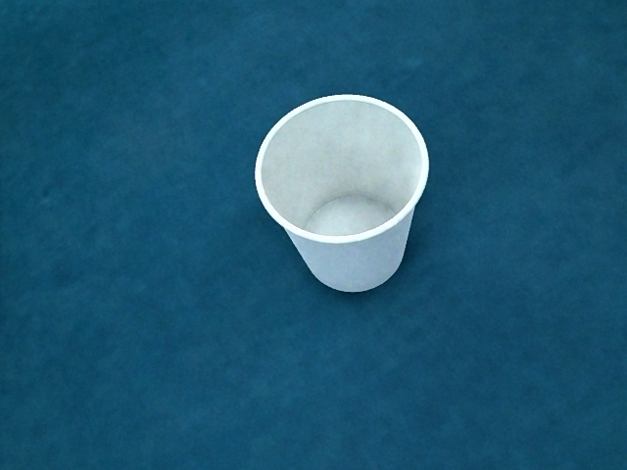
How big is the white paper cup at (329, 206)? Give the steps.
Physical span ≈ 8.5 cm
Edges: (310, 269), (365, 96)
Span in the image = √((365 − 310)² + (269 − 96)²) = 182 px
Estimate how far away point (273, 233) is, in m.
0.340
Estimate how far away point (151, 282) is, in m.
0.337
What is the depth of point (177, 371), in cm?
31.2
